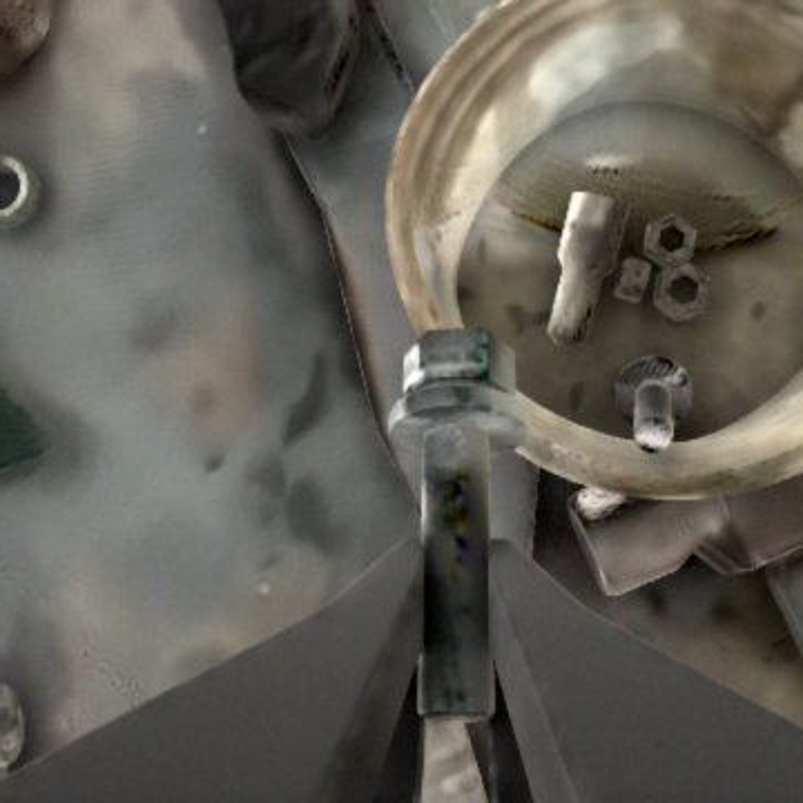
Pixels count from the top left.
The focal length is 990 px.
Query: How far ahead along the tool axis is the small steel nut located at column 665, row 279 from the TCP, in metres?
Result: 0.12 m.
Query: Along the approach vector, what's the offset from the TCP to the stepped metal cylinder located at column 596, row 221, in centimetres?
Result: 12 cm.
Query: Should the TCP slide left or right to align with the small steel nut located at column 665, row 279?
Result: Right.
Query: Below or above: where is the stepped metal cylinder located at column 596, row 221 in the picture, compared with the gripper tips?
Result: Above.
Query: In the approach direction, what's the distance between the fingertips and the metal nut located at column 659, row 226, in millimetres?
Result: 125 mm.
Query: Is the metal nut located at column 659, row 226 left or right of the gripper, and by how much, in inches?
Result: Right by 2 in.
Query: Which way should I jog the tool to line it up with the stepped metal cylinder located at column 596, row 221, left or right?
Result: Right.
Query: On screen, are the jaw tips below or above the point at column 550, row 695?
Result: Above.
